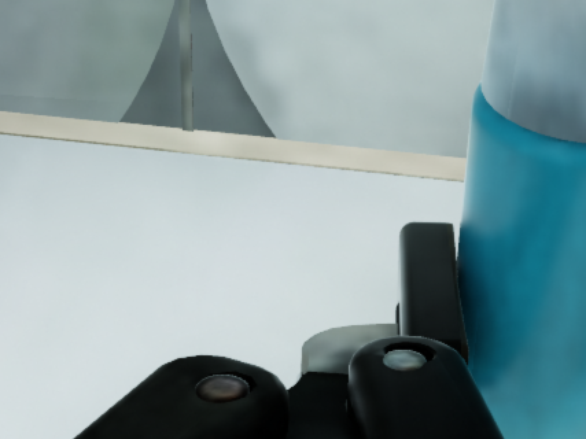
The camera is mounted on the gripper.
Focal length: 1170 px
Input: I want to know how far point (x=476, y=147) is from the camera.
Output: About 141 millimetres
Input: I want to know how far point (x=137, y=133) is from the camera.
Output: About 250 millimetres
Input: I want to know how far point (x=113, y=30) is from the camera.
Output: About 238 millimetres
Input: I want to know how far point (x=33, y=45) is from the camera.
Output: About 243 millimetres
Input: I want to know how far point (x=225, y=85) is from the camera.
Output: About 242 millimetres
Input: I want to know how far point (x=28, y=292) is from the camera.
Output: About 209 millimetres
